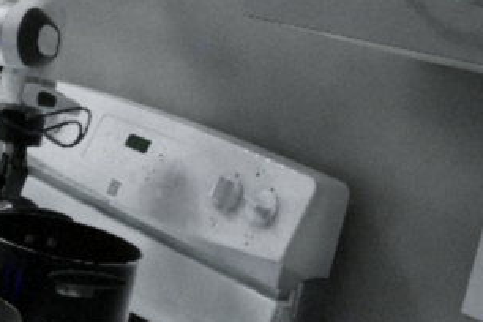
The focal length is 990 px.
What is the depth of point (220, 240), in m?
1.42
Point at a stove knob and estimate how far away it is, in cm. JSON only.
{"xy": [229, 191], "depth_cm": 143.5}
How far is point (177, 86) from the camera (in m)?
1.75
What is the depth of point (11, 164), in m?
1.48
